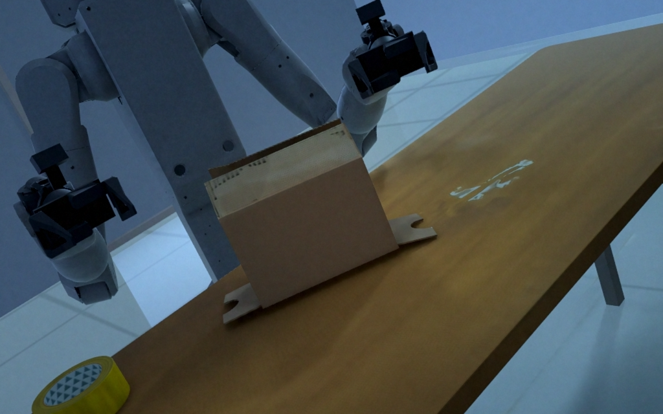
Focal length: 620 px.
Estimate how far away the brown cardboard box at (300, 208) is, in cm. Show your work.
Actual span ≈ 20.2 cm
Opposite edges: (274, 145), (330, 278)
Span in pixels = sqrt((330 - 274)^2 + (278 - 145)^2) = 144 px
Distance from the camera = focal length * actual span / span in pixels = 620 * 20.2 / 144 = 87.0 cm
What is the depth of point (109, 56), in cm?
126.7
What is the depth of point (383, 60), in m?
1.049
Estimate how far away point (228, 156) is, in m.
1.402
